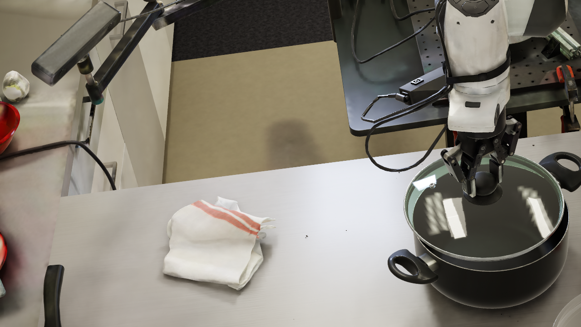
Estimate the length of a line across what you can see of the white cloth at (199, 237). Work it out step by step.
Real size ≈ 17.7 cm
Endpoints: (166, 230), (261, 250)
Size in the image = √((261 − 166)² + (250 − 230)²) = 97 px
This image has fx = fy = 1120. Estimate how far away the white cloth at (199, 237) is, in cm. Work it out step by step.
Depth = focal length × real size ÷ size in the image = 1120 × 17.7 ÷ 97 = 204.4 cm
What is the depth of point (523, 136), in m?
2.206
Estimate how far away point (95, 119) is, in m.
2.566
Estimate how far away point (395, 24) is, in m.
2.307
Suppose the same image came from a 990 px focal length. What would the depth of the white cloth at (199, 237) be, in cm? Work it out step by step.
Depth = focal length × real size ÷ size in the image = 990 × 17.7 ÷ 97 = 180.6 cm
